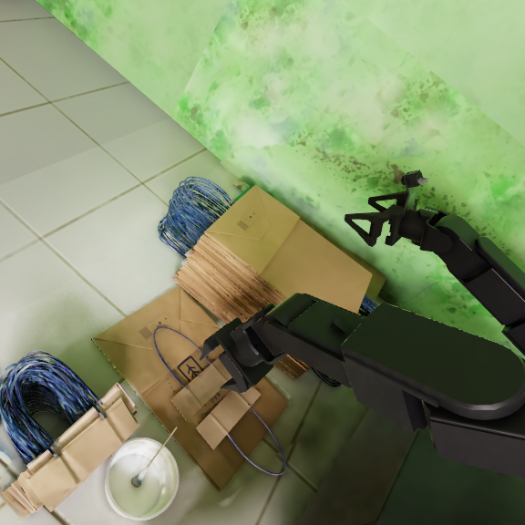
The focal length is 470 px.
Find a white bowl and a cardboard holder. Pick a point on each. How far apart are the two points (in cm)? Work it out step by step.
White bowl: pixel (145, 503), depth ≈ 66.1 cm
Cardboard holder: pixel (56, 479), depth ≈ 55.8 cm
Gap in the image plane ≈ 12.3 cm
Depth gap = 66.1 − 55.8 = 10.3 cm
Straight-line distance = √(gap in the image plane² + depth gap²) = √(12.3² + 10.3²) = 16.0 cm
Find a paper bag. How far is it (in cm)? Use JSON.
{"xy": [252, 236], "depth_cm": 90.2}
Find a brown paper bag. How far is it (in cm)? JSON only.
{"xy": [117, 342], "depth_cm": 80.3}
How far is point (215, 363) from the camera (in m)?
0.868
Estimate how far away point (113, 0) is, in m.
1.263
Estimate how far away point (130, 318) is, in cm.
84.6
